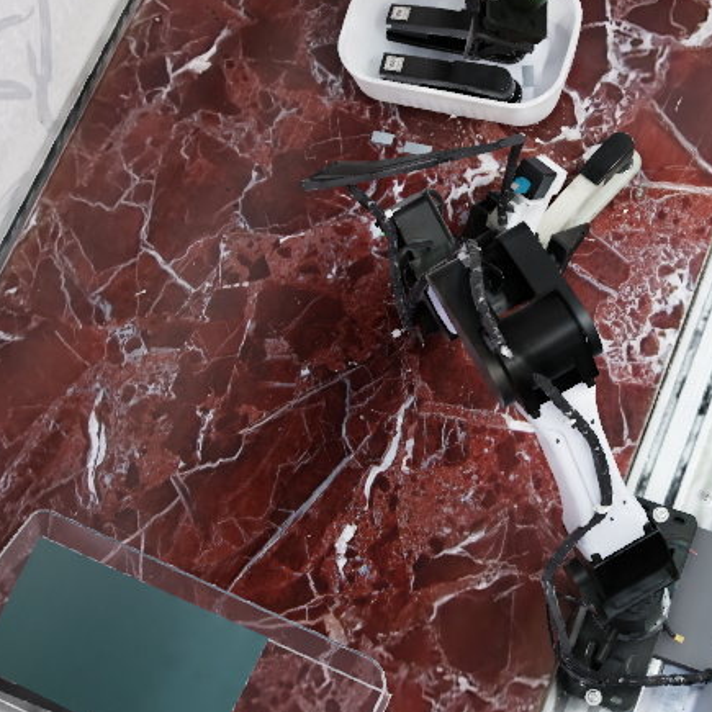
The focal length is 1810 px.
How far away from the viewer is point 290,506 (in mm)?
1803

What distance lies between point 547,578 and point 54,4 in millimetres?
856

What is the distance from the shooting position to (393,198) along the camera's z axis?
1.91m

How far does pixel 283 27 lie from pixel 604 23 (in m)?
0.35

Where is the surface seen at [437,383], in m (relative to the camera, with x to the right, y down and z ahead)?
(0.083, 0.028, 1.829)

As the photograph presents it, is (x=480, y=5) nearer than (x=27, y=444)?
Yes

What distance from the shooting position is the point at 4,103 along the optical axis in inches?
76.30

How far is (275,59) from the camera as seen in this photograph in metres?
2.00

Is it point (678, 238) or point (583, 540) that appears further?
point (678, 238)

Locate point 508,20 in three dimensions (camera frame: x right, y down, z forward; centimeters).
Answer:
(14.6, -32.3, 173.5)

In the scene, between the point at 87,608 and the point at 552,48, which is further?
the point at 552,48

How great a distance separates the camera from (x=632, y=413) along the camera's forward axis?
178.7cm

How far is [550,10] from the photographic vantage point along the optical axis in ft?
6.41

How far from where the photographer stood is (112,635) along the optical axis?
4.687ft

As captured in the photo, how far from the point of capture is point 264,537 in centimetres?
179.5

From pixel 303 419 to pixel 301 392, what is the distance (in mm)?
30

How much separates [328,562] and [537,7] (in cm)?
57.7
